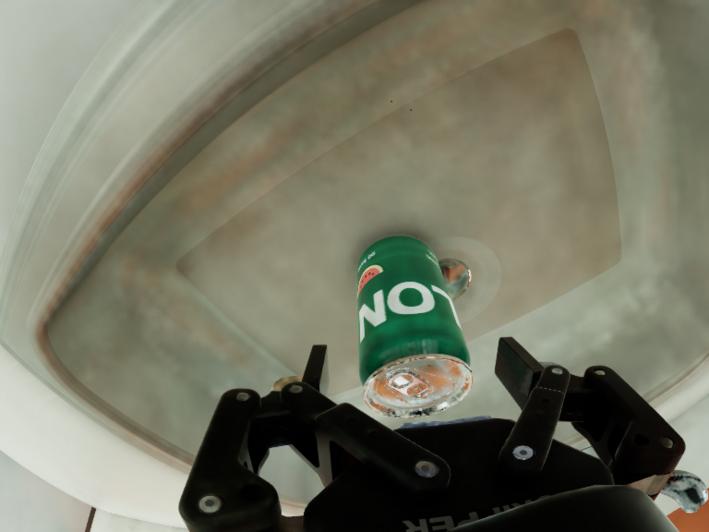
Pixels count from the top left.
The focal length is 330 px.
1. Distance of the green drink can at (414, 332) from the lens? Use a full sentence.
The camera's distance to the green drink can at (414, 332) comes out to 14.3 centimetres.
2. Distance of point (352, 269) from the lens? Use a full sentence.
The camera's distance to point (352, 269) comes out to 23.6 centimetres.
3. Distance of point (186, 95) from the lens? Use a full sentence.
The camera's distance to point (186, 95) comes out to 6.4 centimetres.
4. Distance of point (490, 333) from the lens? Use a full sentence.
The camera's distance to point (490, 333) comes out to 28.0 centimetres.
5. Distance of point (203, 102) from the lens? Use a full sentence.
The camera's distance to point (203, 102) comes out to 6.5 centimetres.
6. Distance of point (188, 434) from the lens? Use a full sentence.
The camera's distance to point (188, 434) comes out to 21.3 centimetres.
